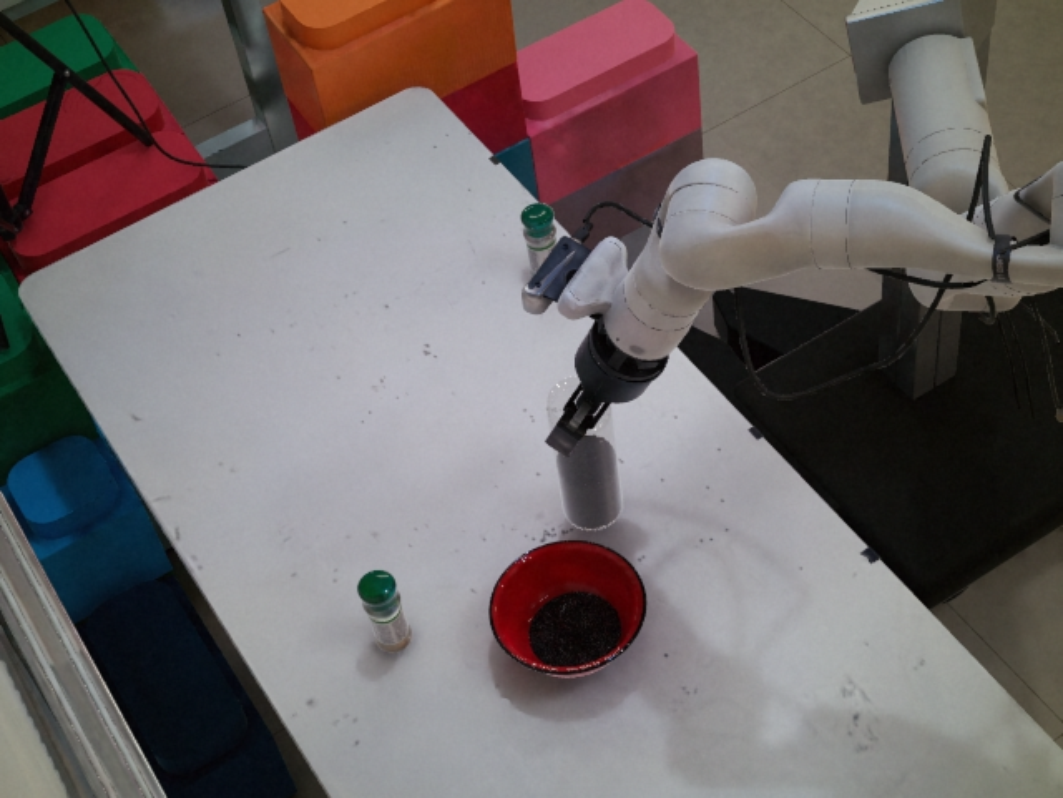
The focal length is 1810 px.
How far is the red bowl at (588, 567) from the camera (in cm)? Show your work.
Physical span ≈ 15.7 cm
Opposite edges: (514, 659), (620, 553)
Span in the image = √((620 − 514)² + (659 − 553)²) = 150 px
Depth = focal length × physical span / span in the image = 1810 × 15.7 / 150 = 189.4 cm
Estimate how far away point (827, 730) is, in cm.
174.6
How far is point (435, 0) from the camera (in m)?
2.444
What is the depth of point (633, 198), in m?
2.904
